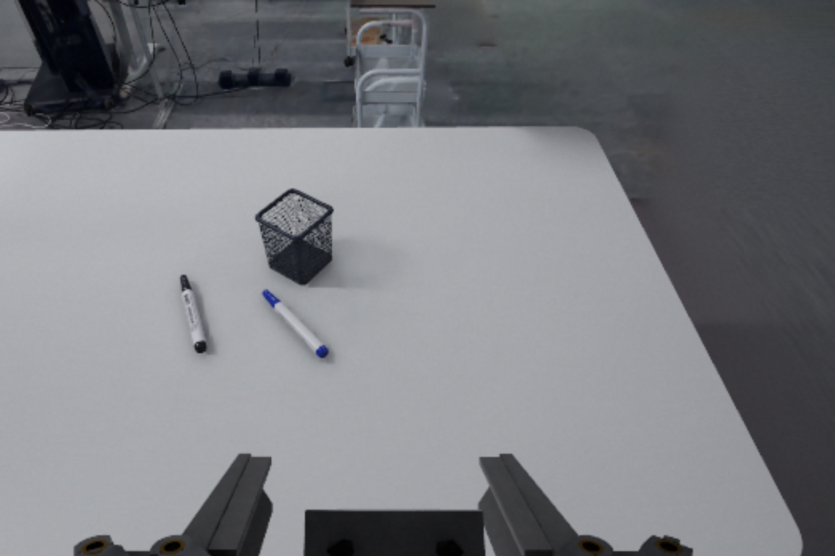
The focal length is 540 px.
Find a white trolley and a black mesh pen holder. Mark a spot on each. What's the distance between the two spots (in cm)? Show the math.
White trolley: at (388, 72), depth ≈ 192.4 cm
Black mesh pen holder: at (288, 269), depth ≈ 74.1 cm
Difference across the image ≈ 76.5 cm
Depth difference = 192.4 - 74.1 = 118.3 cm
Distance = √(difference across the image² + depth difference²) = √(76.5² + 118.3²) = 140.9 cm
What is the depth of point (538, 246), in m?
0.800
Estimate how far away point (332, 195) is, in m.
0.883
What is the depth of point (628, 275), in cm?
76.0
